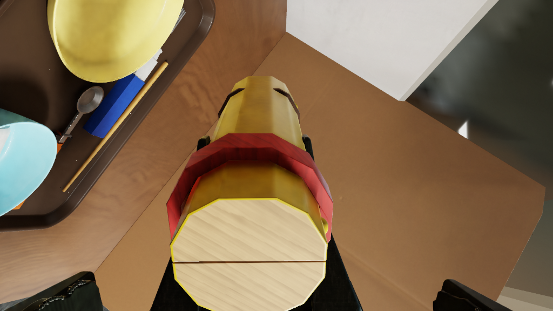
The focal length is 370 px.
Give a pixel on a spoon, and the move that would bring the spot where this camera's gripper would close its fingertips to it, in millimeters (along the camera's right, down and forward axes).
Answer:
[96,95], offset (-223, -111, 366)

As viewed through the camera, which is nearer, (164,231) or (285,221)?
(285,221)

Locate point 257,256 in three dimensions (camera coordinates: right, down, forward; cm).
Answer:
(-0.5, 2.7, 10.0)

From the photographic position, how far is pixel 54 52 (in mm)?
374

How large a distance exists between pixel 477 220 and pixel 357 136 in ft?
1.10

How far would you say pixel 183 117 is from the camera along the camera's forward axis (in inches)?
29.60

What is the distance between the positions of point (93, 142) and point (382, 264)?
64.5 cm

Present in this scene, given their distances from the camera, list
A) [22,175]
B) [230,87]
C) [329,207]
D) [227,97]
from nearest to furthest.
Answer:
[329,207] → [227,97] → [22,175] → [230,87]

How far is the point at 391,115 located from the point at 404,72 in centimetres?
13.8

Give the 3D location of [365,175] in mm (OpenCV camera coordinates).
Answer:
(214, 49, 889)

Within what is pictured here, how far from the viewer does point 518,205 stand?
2.843 feet

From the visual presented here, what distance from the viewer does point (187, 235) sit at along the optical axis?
0.318 ft

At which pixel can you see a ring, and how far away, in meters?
(280,153), 0.108 meters

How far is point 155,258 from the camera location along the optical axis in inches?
33.23

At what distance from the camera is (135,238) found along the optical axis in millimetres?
856

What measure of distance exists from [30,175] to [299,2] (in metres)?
0.65

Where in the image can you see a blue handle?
(107,109)

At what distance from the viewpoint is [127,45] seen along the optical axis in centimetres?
45.8

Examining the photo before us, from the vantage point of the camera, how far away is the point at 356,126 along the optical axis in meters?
0.92

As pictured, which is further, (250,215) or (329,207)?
(329,207)
